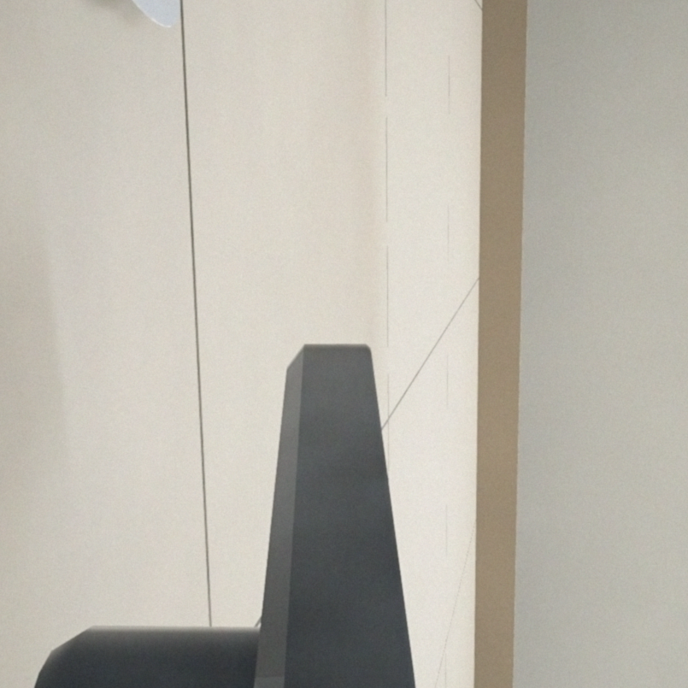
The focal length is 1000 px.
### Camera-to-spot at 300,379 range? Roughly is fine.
9 in or so.

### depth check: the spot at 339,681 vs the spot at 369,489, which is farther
The spot at 369,489, by depth.

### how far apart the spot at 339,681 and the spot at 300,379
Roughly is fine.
4 in or so.

